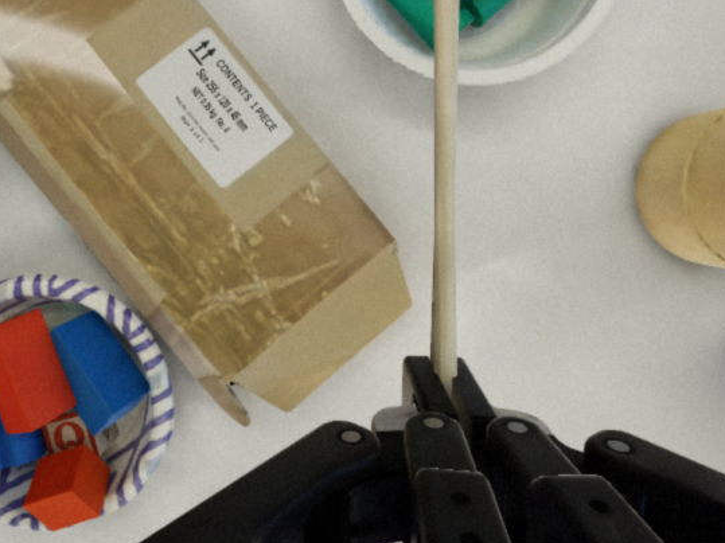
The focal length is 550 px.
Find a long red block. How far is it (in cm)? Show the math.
Location: (39, 397)
Edges: (3, 321), (44, 424)
Size in the image = √((44 − 3)² + (424 − 321)²) = 111 px
Actual size ≈ 6.0 cm
Distance from the camera = focal length × actual size ÷ size in the image = 550 × 6.0 ÷ 111 = 29.7 cm
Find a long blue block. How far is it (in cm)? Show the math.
Location: (115, 371)
Edges: (63, 324), (124, 415)
Size in the image = √((124 − 63)² + (415 − 324)²) = 110 px
Actual size ≈ 6.3 cm
Distance from the camera = focal length × actual size ÷ size in the image = 550 × 6.3 ÷ 110 = 31.5 cm
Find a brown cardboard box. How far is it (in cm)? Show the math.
Location: (301, 277)
Edges: (64, 220), (251, 65)
Size in the image = √((251 − 64)² + (220 − 65)²) = 243 px
Actual size ≈ 13.6 cm
Distance from the camera = focal length × actual size ÷ size in the image = 550 × 13.6 ÷ 243 = 30.8 cm
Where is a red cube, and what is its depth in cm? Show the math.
Location: (62, 484)
Edges: (55, 453), (77, 522)
Size in the image = √((77 − 55)² + (522 − 453)²) = 72 px
Actual size ≈ 4.0 cm
Distance from the camera = focal length × actual size ÷ size in the image = 550 × 4.0 ÷ 72 = 30.6 cm
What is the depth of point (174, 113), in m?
0.29
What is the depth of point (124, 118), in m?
0.29
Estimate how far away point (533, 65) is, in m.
0.28
